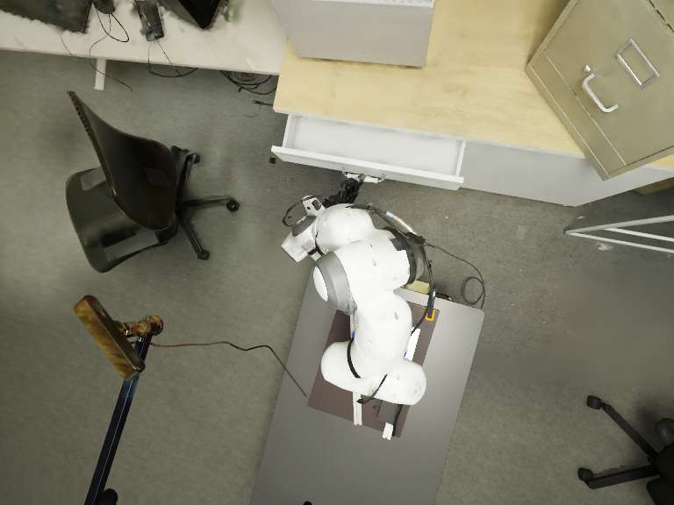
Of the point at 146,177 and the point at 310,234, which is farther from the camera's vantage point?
the point at 146,177

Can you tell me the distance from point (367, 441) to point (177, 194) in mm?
1584

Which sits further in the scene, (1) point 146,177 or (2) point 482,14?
(1) point 146,177

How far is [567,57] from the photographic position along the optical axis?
90.4 cm

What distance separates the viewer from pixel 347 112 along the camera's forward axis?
1.173 m

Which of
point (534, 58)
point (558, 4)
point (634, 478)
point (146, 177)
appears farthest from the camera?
point (634, 478)

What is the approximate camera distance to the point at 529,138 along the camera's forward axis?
3.570 ft

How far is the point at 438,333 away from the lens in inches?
50.38

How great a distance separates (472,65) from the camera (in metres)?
1.117

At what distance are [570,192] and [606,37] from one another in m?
0.914

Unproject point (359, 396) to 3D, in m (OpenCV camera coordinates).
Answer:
(0.074, 0.480, 1.280)

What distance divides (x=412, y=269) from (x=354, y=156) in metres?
0.699

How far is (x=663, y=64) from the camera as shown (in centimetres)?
69.2

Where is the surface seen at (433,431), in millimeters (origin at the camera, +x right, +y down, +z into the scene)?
(322, 595, 1276)

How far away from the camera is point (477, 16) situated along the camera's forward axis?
111.7cm

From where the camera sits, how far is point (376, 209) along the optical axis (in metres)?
0.729

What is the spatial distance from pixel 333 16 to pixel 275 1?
0.141m
